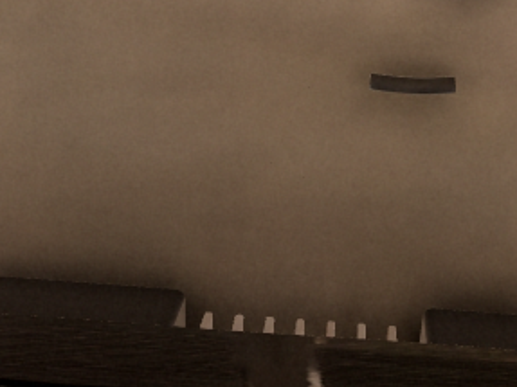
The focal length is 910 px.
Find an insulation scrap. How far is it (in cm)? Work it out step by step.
Pixel: (440, 87)
Edge pixels: (369, 83), (455, 86)
Size in the image = sqrt((455 - 369)^2 + (86 - 83)^2) = 86 px
True size: about 1.6 cm
Depth = focal length * true size / size in the image = 910 * 1.6 / 86 = 16.9 cm
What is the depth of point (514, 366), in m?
0.165
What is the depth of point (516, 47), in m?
0.171
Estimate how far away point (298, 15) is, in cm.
16.8
